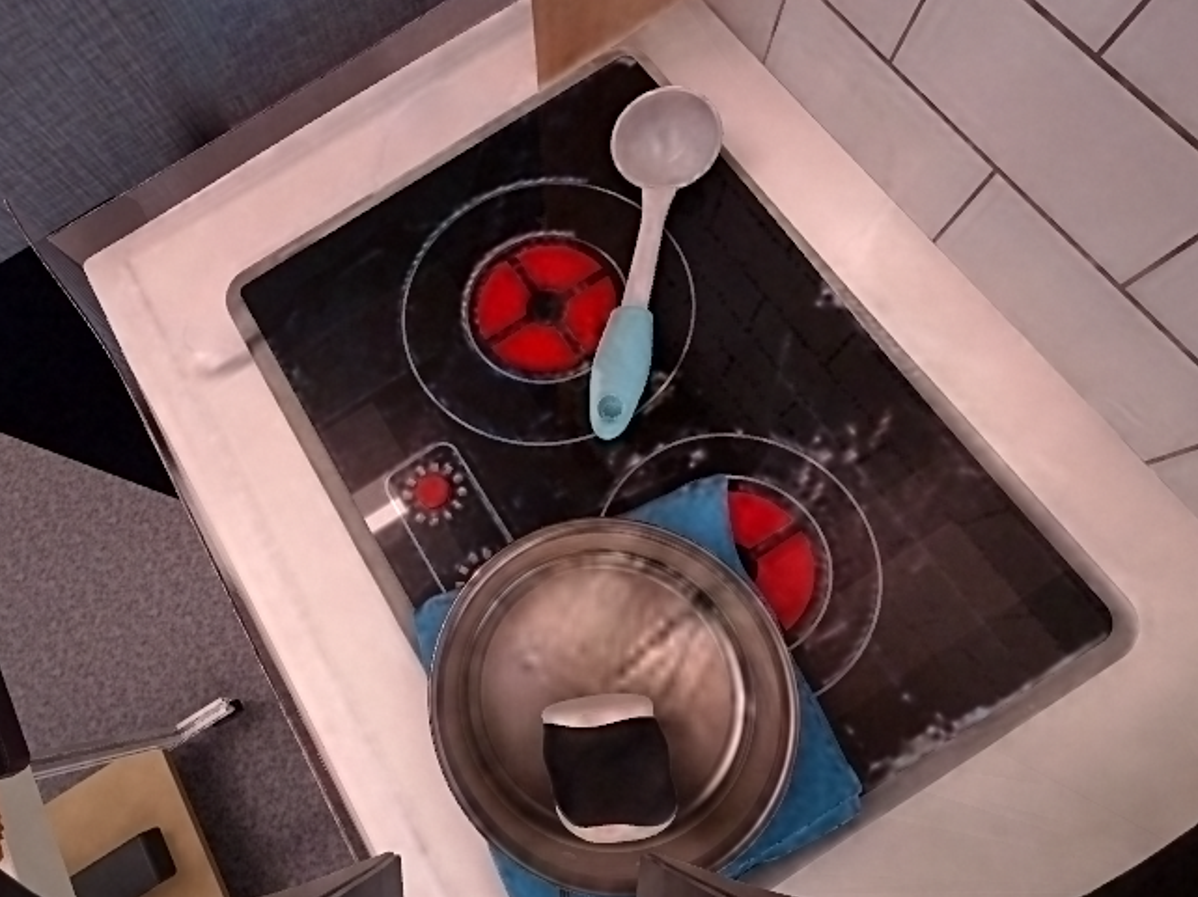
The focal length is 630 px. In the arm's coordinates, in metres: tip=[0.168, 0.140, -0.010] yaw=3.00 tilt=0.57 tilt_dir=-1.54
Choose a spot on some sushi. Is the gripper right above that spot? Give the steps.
Sushi: at (598, 737)
Going straight down, the gripper lands at: (542, 782)
Offset right in the picture ≈ 0.016 m
Offset up in the picture ≈ 0.016 m
Picture right, in the arm's axes = (cos(yaw), sin(yaw)) = (cos(3.00), sin(3.00)) = (-0.990, 0.141)
Picture up, in the arm's axes = (-sin(yaw), cos(yaw)) = (-0.141, -0.990)
Move = offset right × picture right + offset up × picture up = 0.016 × (-0.990, 0.141) + 0.016 × (-0.141, -0.990) = (-0.018, -0.014) m
Goal = tip + move = (0.168, 0.140) + (-0.018, -0.014) = (0.150, 0.126) m
Length of the move = √((-0.018)² + (-0.014)²) = 0.023 m
Lined up (within 0.02 m)? 0.023 ≥ 0.02, so no
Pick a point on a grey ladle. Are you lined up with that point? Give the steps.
Grey ladle: at (680, 122)
Going straight down, the gripper lands at: (542, 782)
Offset right in the picture ≈ 0.053 m
Offset up in the picture ≈ 0.228 m
Picture right, in the arm's axes = (cos(yaw), sin(yaw)) = (cos(3.00), sin(3.00)) = (-0.990, 0.141)
Picture up, in the arm's axes = (-sin(yaw), cos(yaw)) = (-0.141, -0.990)
Move = offset right × picture right + offset up × picture up = 0.053 × (-0.990, 0.141) + 0.228 × (-0.141, -0.990) = (-0.085, -0.218) m
Goal = tip + move = (0.168, 0.140) + (-0.085, -0.218) = (0.083, -0.078) m
Length of the move = √((-0.085)² + (-0.218)²) = 0.234 m
Lined up (within 0.02 m)? 0.234 ≥ 0.02, so no
